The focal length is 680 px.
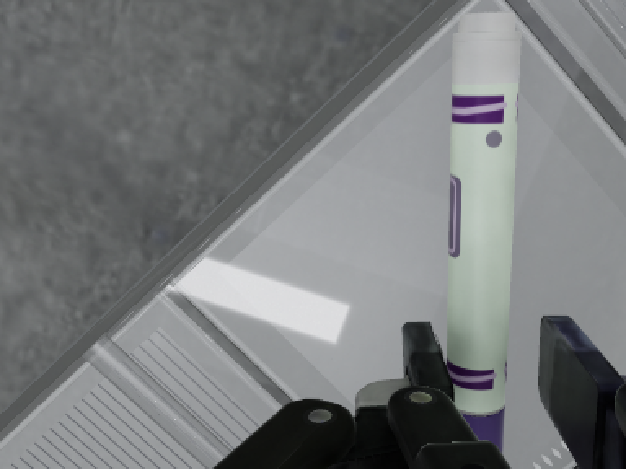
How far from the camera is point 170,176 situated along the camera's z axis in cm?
17.2

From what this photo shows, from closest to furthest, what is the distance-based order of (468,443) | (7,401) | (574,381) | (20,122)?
(468,443)
(574,381)
(20,122)
(7,401)

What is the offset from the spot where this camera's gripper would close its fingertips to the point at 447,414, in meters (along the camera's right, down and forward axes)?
(-0.020, 0.000, -0.052)

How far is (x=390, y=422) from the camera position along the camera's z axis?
121mm

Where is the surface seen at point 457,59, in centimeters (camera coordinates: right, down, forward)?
(3.2, -3.9, 14.9)

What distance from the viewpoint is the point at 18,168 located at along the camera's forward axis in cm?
16.5

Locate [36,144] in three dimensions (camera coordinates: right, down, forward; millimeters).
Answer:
(-67, -22, 165)

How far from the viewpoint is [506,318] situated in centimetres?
16.2

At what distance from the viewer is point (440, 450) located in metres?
0.098

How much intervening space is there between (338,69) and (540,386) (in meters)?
0.093

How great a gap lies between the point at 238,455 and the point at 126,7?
11.0 cm

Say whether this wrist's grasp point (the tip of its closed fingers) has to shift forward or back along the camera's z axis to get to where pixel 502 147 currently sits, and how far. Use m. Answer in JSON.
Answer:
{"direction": "back", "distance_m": 0.018}

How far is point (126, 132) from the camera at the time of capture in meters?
0.170

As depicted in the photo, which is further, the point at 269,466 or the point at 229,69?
the point at 229,69

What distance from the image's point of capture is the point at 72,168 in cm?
16.7

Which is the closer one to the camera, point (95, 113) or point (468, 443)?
point (468, 443)

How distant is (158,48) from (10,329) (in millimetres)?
86

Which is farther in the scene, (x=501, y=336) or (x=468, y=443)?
(x=501, y=336)

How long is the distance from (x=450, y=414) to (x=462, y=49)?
0.078 metres

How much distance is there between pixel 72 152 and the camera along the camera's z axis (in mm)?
167

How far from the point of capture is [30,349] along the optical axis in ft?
0.608

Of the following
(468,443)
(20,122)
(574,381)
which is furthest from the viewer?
(20,122)

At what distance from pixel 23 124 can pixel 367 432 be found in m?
0.110

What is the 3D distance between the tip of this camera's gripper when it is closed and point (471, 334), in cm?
1.1

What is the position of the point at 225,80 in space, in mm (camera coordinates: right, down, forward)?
(-21, -38, 167)

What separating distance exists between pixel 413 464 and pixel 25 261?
120 millimetres
